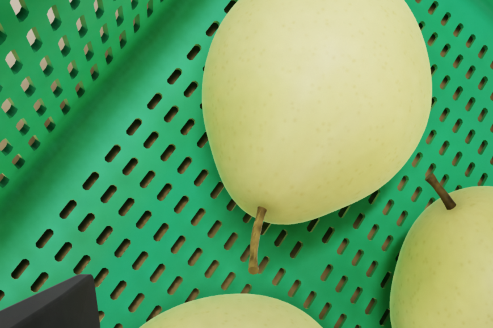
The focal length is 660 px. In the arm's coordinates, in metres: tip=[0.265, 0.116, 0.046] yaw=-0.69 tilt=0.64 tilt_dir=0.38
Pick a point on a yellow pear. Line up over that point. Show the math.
Yellow pear: pixel (327, 106)
Where the gripper would land: (201, 274)
Error right in the image ≈ 0.017 m
Error up in the image ≈ 0.047 m
Image right, in the arm's axes = (cos(yaw), sin(yaw)) = (cos(-0.69), sin(-0.69)) = (0.771, -0.637)
Image up, in the arm's axes = (-sin(yaw), cos(yaw)) = (0.637, 0.771)
Move = error right · image right + error up · image up = 0.017 · (0.771, -0.637) + 0.047 · (0.637, 0.771) = (0.043, 0.025) m
New position = tip + move = (0.265, 0.116) + (0.043, 0.025) = (0.308, 0.141) m
Length of the move = √(0.043² + 0.025²) = 0.050 m
Lined up before the move (within 0.02 m)? 0.050 ≥ 0.02, so no
